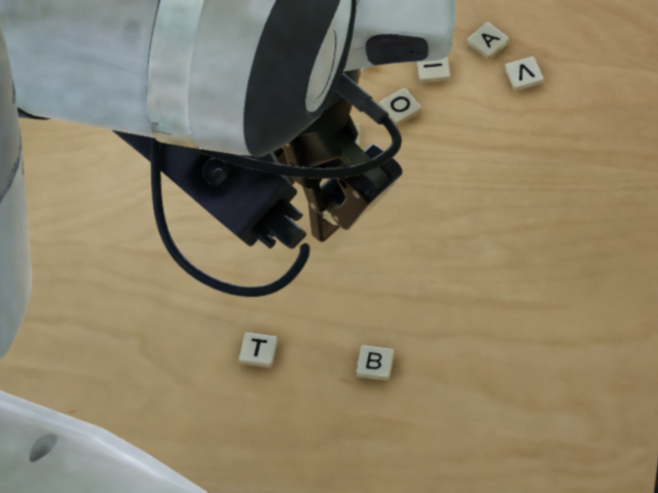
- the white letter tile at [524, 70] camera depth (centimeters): 157
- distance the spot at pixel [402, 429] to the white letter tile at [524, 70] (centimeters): 25
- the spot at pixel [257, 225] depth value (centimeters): 127
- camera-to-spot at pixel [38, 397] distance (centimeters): 147
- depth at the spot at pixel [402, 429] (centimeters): 144
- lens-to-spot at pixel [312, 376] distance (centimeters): 147
